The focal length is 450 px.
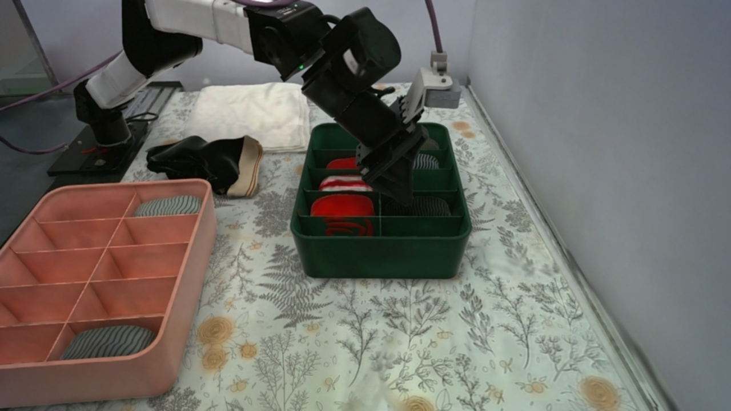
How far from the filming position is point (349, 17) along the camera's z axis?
1.502ft

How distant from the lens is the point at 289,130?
0.94 meters

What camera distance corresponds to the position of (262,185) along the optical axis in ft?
2.66

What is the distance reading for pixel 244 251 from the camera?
2.223ft

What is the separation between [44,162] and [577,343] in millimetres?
982

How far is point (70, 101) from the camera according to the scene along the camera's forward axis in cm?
110.5

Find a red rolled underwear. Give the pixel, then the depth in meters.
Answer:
(357, 208), 0.641 meters

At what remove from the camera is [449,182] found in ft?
2.42

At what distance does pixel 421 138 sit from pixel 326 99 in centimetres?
12.1

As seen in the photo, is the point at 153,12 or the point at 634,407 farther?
the point at 153,12

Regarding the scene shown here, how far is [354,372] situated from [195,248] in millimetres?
255

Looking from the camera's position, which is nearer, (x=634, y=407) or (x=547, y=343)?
(x=634, y=407)

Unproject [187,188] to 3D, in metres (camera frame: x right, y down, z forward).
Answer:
(-0.270, -0.026, 0.685)

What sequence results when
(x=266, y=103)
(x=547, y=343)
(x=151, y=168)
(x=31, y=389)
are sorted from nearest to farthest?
(x=31, y=389)
(x=547, y=343)
(x=151, y=168)
(x=266, y=103)

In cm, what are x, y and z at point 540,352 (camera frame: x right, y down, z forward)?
(20.7, 17.4, 53.6)

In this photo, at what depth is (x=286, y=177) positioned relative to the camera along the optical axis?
0.83 metres

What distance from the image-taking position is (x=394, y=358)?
532 mm

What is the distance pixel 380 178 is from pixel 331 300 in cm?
17.5
